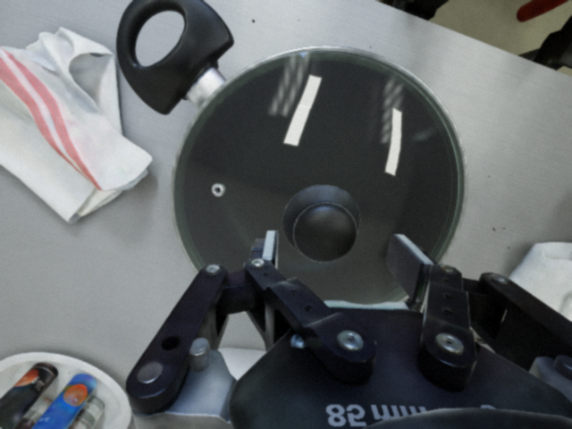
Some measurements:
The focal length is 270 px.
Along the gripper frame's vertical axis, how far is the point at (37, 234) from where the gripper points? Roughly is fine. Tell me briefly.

The gripper should go 0.07 meters down.

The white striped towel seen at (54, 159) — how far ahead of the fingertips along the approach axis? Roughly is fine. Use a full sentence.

Measured along the approach axis, the fingertips are short of the white striped towel seen at (54, 159) by 0.15 meters.

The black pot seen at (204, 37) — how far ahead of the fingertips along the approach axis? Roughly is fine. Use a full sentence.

Measured along the approach axis, the fingertips are short of the black pot seen at (204, 37) by 0.06 meters.

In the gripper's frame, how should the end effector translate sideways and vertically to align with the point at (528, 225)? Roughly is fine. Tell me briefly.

Shift 0.29 meters right and 0.06 meters down.

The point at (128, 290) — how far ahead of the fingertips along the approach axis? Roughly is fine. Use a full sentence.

Measured along the approach axis, the fingertips are short of the point at (128, 290) by 0.17 meters.

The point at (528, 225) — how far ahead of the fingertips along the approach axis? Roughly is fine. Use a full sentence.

Measured along the approach axis, the fingertips are short of the point at (528, 225) by 0.17 meters.

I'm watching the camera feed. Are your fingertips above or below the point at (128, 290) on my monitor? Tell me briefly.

The fingertips appear above the point at (128, 290) in the image.

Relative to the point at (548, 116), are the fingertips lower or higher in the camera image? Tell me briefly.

The fingertips are lower in the camera image.

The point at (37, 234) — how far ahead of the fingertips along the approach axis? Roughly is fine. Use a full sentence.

Measured along the approach axis, the fingertips are short of the point at (37, 234) by 0.16 meters.

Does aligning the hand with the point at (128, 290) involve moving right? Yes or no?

No

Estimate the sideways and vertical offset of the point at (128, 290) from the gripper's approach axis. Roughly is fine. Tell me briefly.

Go 0.26 meters left and 0.16 meters down.

